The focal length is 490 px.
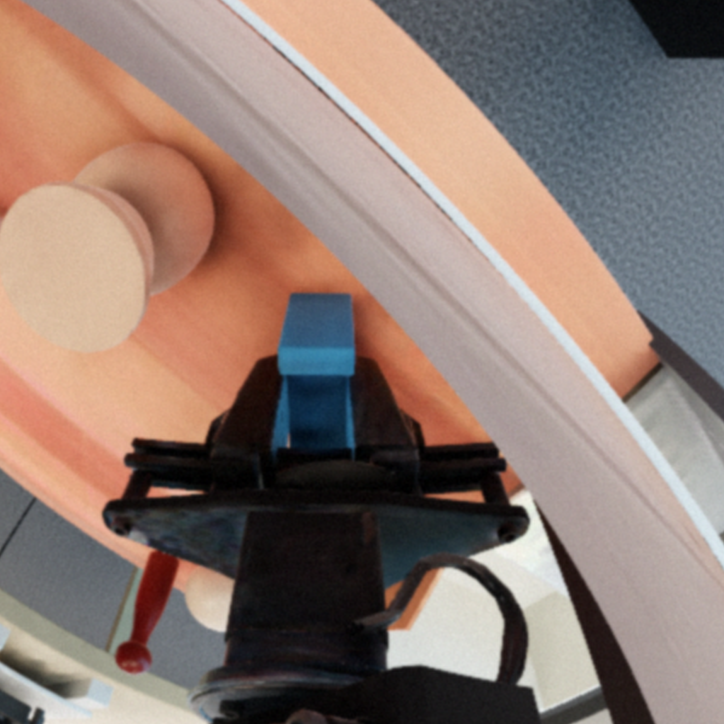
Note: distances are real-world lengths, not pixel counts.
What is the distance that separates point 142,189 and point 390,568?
0.371ft

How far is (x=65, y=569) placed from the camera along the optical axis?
3.810ft

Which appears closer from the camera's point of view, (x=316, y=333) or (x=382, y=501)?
(x=382, y=501)

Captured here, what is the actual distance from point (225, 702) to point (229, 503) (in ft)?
0.148

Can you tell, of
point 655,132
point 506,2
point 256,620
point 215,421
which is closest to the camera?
point 256,620

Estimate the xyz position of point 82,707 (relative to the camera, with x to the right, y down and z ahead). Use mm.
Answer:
(-214, 299, 289)

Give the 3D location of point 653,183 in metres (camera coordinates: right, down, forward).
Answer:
(0.475, -0.262, 0.652)

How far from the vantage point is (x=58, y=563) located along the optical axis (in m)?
1.145

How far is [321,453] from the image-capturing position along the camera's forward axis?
0.125m

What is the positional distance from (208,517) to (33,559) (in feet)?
4.962

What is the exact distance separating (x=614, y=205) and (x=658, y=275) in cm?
16.9

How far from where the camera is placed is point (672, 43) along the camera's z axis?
50.3 cm

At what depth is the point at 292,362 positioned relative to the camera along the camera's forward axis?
12.6 cm

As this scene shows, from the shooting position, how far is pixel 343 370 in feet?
0.419

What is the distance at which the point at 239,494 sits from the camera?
0.101m

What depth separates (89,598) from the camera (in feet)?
4.077
